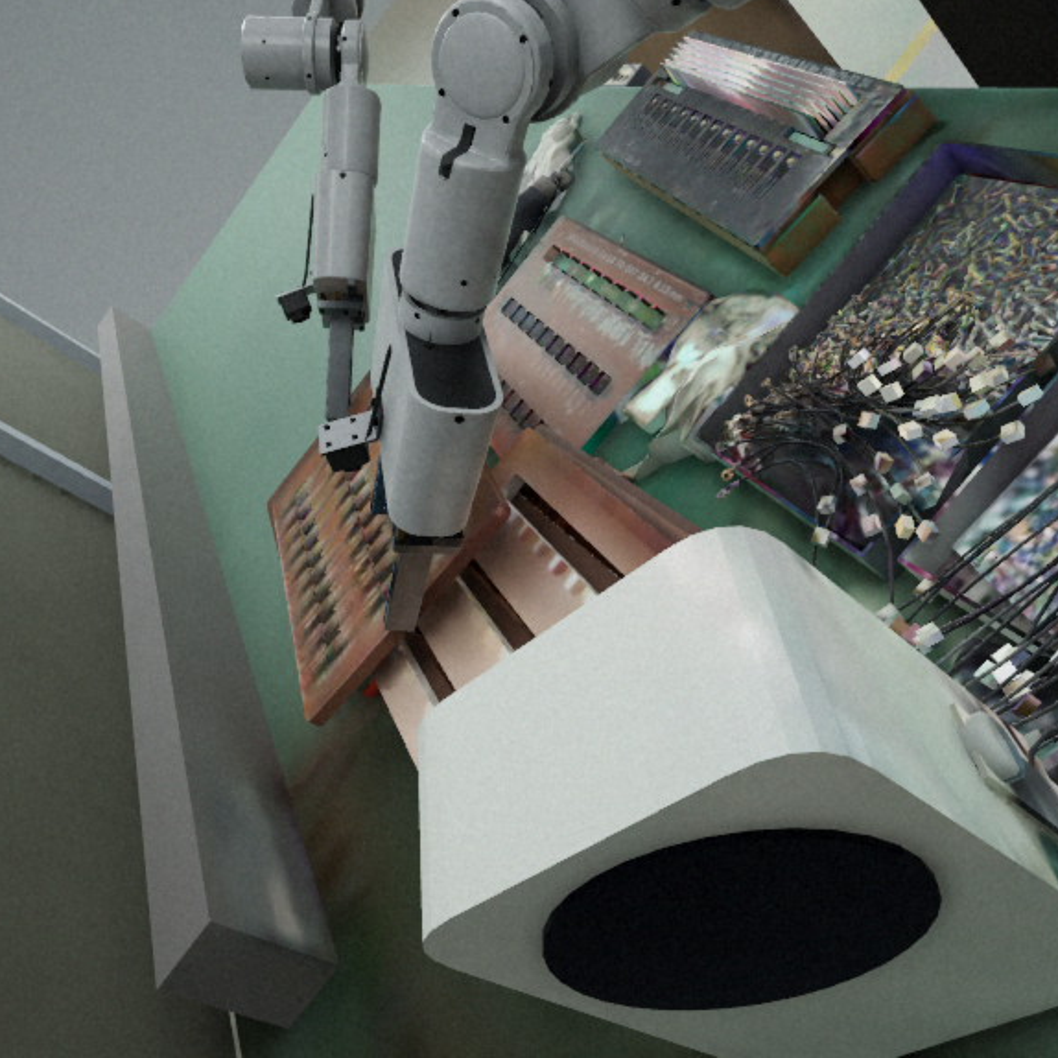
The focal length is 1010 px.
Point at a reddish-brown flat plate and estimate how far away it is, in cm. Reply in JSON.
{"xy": [555, 387], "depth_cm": 82.9}
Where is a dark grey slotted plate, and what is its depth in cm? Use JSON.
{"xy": [655, 152], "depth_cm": 84.9}
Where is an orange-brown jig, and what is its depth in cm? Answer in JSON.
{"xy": [817, 222], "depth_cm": 67.2}
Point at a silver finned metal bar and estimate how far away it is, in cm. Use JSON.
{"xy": [743, 83], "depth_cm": 77.6}
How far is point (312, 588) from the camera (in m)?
0.765
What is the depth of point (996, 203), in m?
0.574
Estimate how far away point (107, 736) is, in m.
1.051
